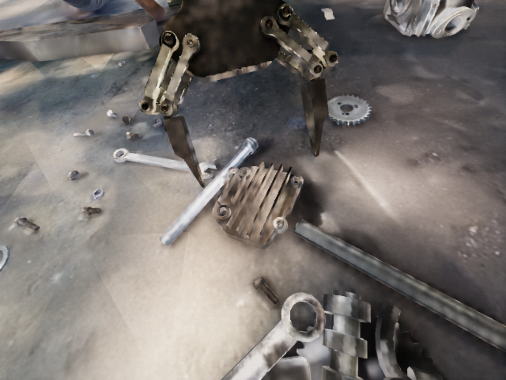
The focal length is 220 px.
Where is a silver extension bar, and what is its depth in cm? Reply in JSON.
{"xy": [179, 224], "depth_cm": 21.7}
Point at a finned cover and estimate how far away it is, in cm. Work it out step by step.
Position in the image: (264, 207)
Opposite edges: (241, 242), (271, 162)
Span in the image = sqrt((271 - 241)^2 + (242 - 162)^2) = 85 px
Actual span ≈ 8.8 cm
Distance from the camera = focal length * actual span / span in the image = 220 * 8.8 / 85 = 22.8 cm
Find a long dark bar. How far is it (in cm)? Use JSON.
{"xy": [313, 233], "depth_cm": 19.3}
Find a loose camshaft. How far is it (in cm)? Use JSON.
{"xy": [339, 340], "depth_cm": 13.2}
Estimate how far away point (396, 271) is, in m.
0.168
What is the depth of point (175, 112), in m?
0.171
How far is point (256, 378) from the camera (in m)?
0.133
